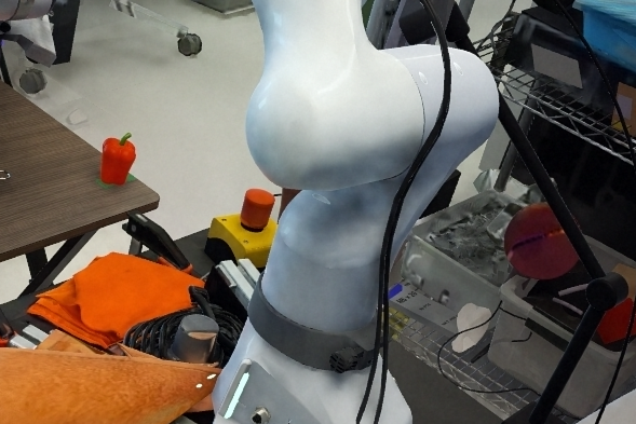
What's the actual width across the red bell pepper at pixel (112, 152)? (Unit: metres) 0.05 metres
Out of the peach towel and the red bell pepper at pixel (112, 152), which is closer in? The peach towel
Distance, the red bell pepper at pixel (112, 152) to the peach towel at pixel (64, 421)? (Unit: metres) 0.62 metres
